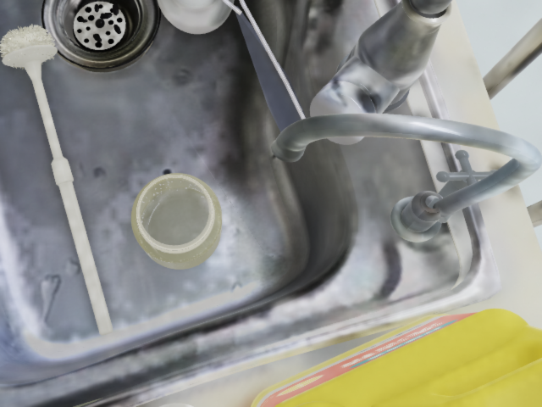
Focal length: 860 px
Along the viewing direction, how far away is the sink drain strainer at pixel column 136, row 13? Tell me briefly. 832 mm or so.
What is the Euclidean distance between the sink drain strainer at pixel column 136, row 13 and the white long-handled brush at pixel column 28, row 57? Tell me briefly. Estimated: 123 mm.
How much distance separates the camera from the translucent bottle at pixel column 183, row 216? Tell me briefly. 784 mm from the camera.
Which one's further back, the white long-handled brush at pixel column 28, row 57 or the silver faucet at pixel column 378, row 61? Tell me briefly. Looks like the white long-handled brush.
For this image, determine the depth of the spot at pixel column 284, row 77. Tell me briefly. Depth: 514 mm.
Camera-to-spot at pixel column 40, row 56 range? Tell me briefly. Approximately 769 mm.
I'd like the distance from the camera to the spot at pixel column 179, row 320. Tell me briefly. Roughly 756 mm.
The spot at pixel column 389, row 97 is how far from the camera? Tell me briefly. Close to 549 mm.
